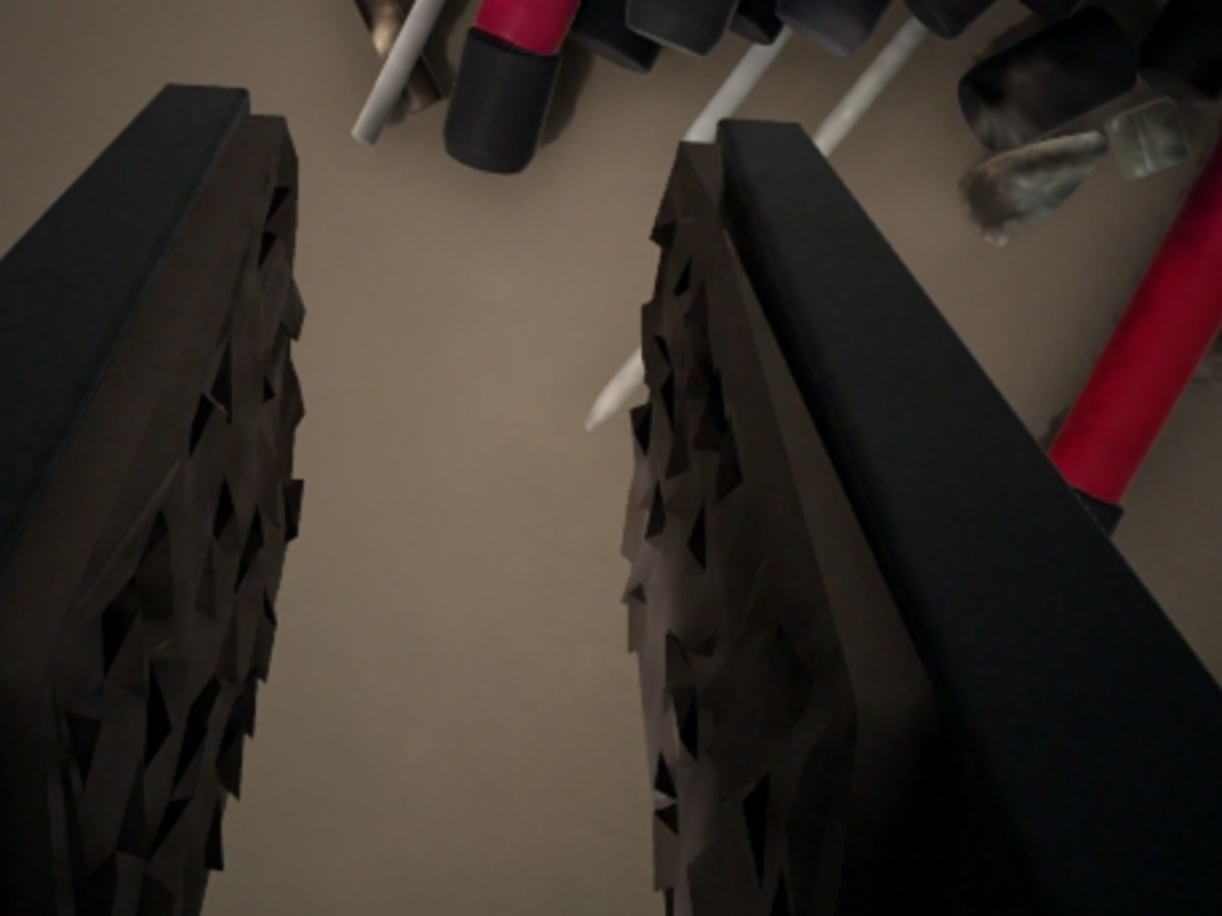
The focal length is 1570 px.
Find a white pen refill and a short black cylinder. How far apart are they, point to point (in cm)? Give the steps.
White pen refill: at (917, 35), depth ≈ 17.4 cm
Short black cylinder: at (1055, 94), depth ≈ 17.1 cm
Difference in the image plane ≈ 1.6 cm
Depth difference = 17.4 - 17.1 = 0.3 cm
Distance = √(difference in the image plane² + depth difference²) = √(1.6² + 0.3²) = 1.6 cm
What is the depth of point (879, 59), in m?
0.175
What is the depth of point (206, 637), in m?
0.059
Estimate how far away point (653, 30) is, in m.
0.162
